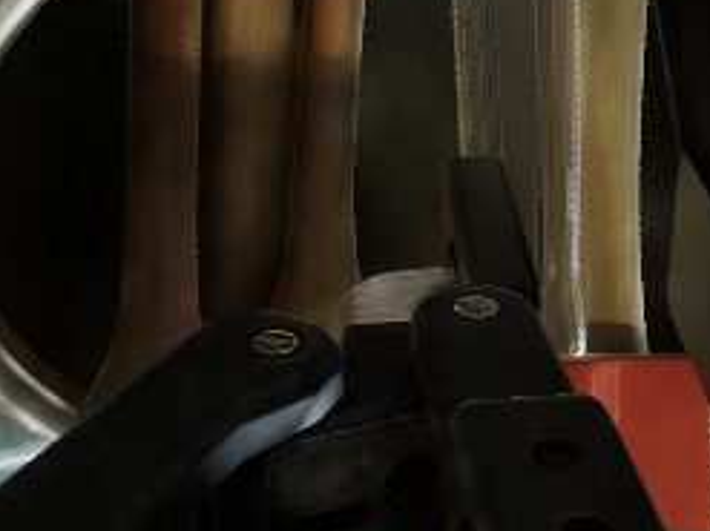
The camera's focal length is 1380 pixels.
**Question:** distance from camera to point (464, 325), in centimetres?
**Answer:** 12.3 centimetres

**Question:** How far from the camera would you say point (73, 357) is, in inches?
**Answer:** 7.1 inches

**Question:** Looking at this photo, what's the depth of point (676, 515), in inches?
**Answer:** 7.4 inches

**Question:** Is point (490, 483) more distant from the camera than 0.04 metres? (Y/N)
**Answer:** Y

